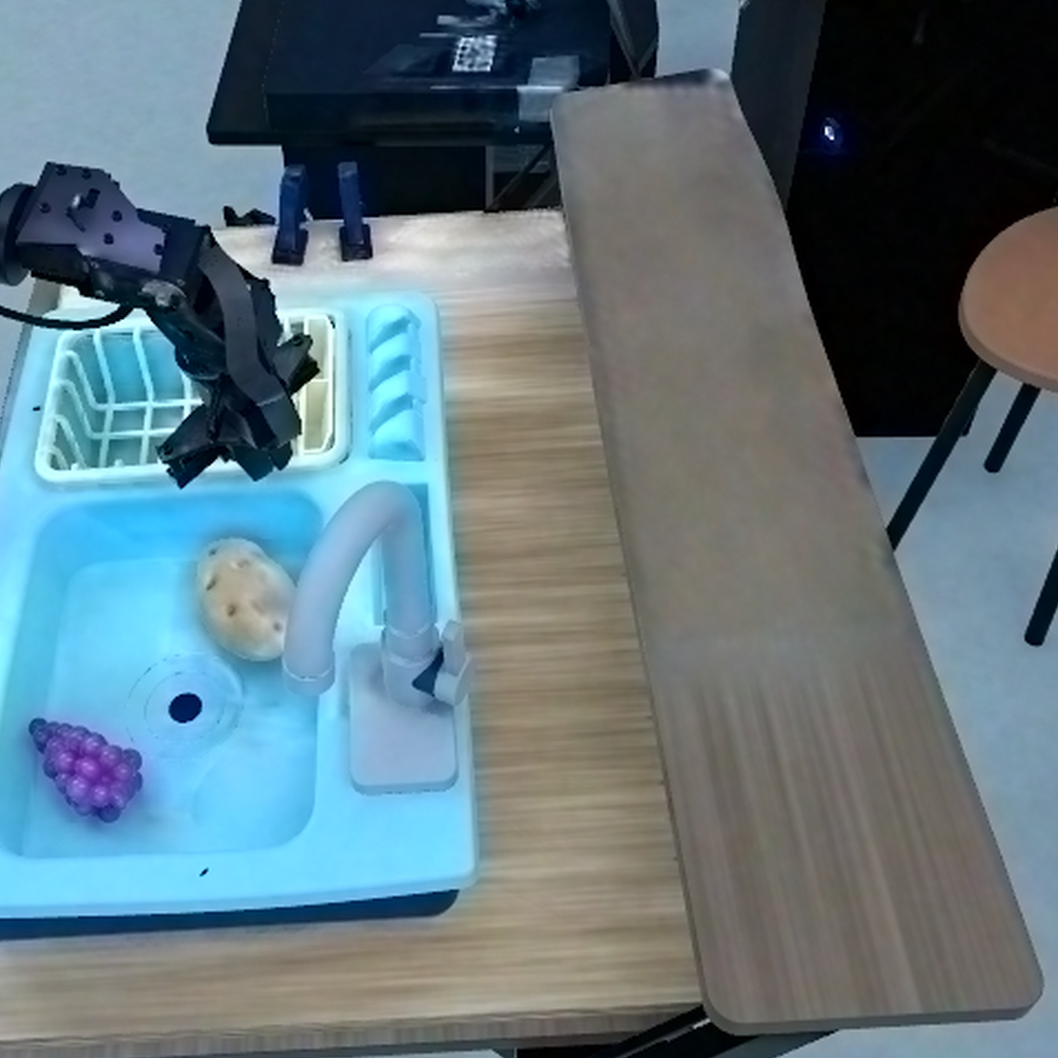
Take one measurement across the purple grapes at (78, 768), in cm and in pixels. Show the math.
Actual span ≈ 3.8 cm
Edge pixels: (64, 800), (96, 732)
Apparent span = √((96 − 64)² + (800 − 732)²) = 75 px
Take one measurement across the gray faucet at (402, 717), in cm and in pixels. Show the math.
Actual span ≈ 5.0 cm
Edge pixels: (350, 719), (454, 716)
Apparent span = √((454 − 350)² + (719 − 716)²) = 104 px
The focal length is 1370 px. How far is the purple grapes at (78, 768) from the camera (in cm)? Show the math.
Distance from the camera = focal length × actual span / apparent span = 1370 × 3.8 / 75 = 69.4 cm
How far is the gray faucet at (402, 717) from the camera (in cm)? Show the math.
Distance from the camera = focal length × actual span / apparent span = 1370 × 5.0 / 104 = 65.9 cm
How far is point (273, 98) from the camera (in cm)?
127.4
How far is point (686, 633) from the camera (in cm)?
68.3
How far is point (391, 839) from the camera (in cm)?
62.9
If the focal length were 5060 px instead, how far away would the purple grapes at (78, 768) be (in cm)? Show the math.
Distance from the camera = focal length × actual span / apparent span = 5060 × 3.8 / 75 = 256.4 cm
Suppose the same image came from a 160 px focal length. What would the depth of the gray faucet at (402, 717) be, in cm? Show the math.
Distance from the camera = focal length × actual span / apparent span = 160 × 5.0 / 104 = 7.7 cm
